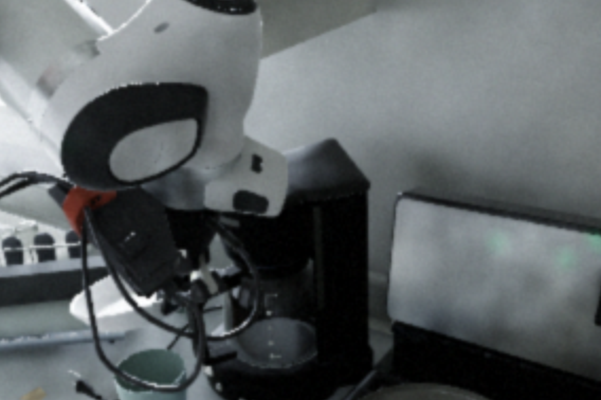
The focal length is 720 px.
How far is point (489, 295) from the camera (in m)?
0.850
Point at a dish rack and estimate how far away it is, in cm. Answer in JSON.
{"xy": [24, 305], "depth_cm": 113.2}
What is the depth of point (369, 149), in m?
1.024
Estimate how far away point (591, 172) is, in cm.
84.5
